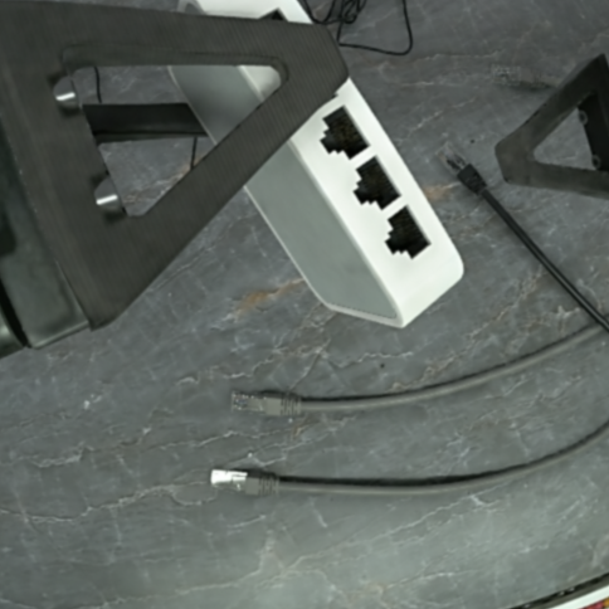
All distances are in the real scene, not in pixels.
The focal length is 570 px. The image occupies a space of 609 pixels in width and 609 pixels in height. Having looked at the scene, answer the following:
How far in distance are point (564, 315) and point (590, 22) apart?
250 millimetres

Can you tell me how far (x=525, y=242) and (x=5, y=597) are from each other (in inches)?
17.26

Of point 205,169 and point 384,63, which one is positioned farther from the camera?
point 384,63

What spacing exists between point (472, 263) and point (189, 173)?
299mm

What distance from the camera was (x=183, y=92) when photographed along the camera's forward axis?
181 mm

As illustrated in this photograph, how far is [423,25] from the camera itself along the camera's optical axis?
1.296ft

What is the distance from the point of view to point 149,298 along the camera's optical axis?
367 millimetres

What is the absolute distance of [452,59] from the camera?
0.392m

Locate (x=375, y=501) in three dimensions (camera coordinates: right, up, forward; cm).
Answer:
(4.6, -12.7, 35.5)

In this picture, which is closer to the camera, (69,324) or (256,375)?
(69,324)

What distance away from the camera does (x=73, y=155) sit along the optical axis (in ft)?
0.310

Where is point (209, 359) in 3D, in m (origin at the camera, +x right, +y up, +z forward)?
(-0.060, -0.036, 0.364)

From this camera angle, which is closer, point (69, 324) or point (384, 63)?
point (69, 324)

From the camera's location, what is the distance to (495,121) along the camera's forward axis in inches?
15.21

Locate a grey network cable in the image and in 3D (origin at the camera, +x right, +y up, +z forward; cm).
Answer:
(242,399), at (-3.8, -5.9, 35.2)

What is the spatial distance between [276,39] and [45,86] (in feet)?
0.170

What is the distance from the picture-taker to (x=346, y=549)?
13.81 inches

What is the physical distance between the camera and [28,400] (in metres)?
0.358

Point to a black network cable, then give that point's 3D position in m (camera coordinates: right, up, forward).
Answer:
[466, 180], at (0.109, 0.081, 0.369)
